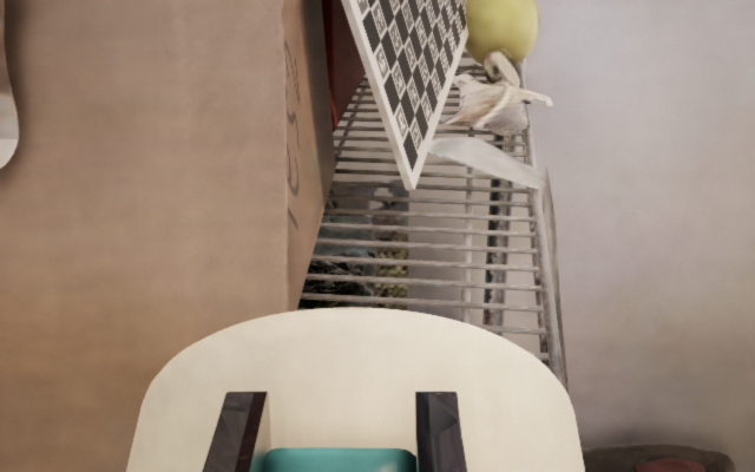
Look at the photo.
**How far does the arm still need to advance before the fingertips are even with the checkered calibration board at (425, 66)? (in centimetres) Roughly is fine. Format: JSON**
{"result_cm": 44}

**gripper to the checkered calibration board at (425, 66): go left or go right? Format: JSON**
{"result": "right"}

